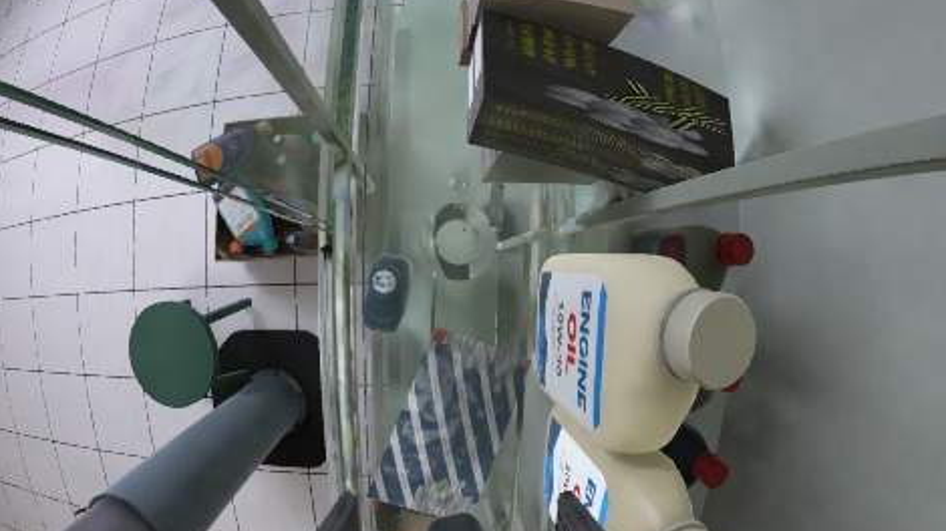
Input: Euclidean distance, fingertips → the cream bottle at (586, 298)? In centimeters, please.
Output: Approx. 15.4 centimeters
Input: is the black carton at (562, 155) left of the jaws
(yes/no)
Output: No
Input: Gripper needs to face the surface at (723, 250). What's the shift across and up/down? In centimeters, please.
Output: 31.6 centimeters to the right, then 15.9 centimeters up
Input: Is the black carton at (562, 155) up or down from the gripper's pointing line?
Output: Up
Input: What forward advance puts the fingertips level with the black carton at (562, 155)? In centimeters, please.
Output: Approx. 17.5 centimeters
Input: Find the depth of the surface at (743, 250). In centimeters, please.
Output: Approx. 41.1 centimeters
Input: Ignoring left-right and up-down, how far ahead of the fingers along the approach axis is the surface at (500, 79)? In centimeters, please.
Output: Approx. 9.0 centimeters
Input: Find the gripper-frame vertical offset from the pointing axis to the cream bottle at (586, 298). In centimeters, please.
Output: 9.5 centimeters up
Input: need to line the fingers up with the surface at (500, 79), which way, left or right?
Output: Right
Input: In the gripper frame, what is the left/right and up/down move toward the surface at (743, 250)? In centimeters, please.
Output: 33.7 centimeters to the right, then 15.9 centimeters up
